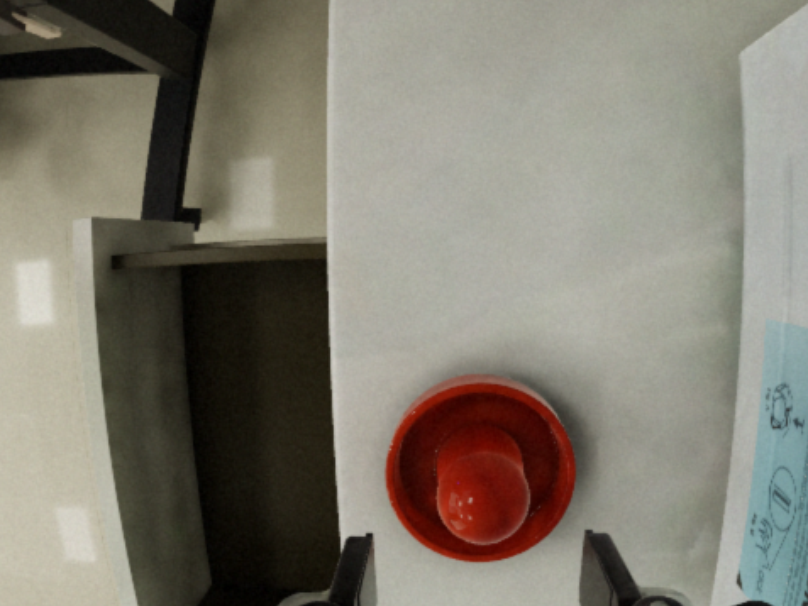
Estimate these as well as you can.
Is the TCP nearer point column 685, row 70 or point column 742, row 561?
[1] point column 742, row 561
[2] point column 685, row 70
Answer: 1
